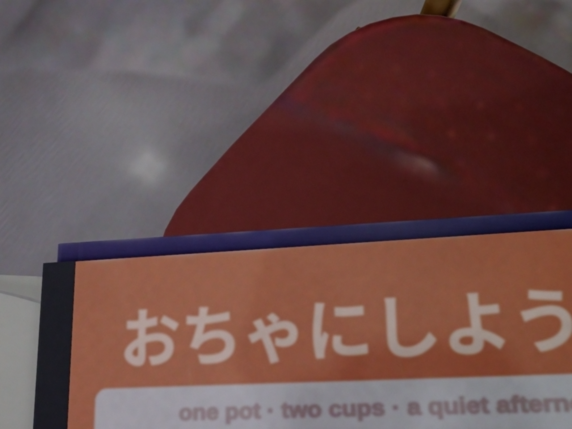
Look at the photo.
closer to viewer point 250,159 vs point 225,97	Point 250,159.
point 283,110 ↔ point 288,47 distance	52.7 centimeters.
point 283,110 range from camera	54.6 centimeters.
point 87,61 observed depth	110.4 centimeters.
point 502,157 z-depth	50.1 centimeters.
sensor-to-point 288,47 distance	104.2 centimeters.
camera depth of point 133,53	109.2 centimeters.
